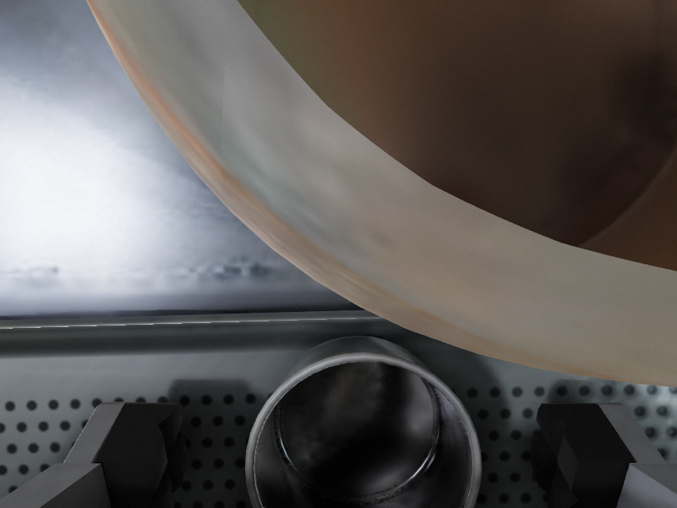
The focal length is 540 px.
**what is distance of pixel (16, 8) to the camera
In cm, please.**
11.7 cm

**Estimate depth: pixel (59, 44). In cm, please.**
11.8 cm

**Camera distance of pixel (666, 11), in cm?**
11.8 cm

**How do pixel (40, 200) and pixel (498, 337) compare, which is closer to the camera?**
Pixel (498, 337)

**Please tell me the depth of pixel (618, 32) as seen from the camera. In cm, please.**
11.9 cm

